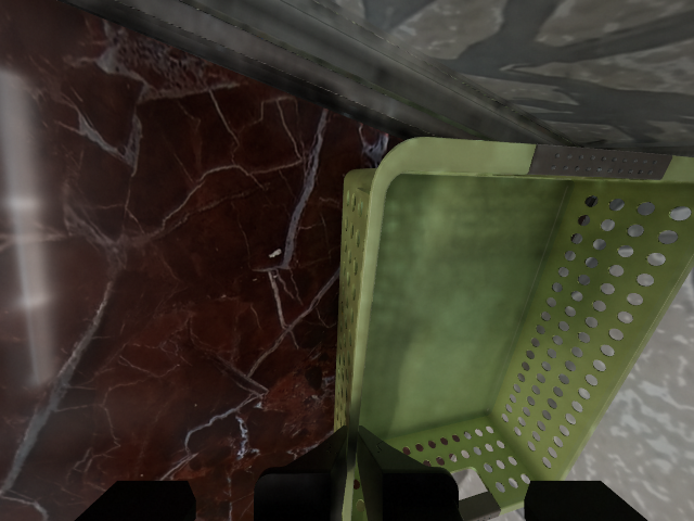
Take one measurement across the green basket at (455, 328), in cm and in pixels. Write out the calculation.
Actual size ≈ 21.4 cm
Edge pixels: (337, 326), (649, 339)
Size in pixels = √((649 - 337)² + (339 - 326)²) = 312 px
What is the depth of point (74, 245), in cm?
13.5
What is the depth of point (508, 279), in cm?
23.1
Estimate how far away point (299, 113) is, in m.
0.14
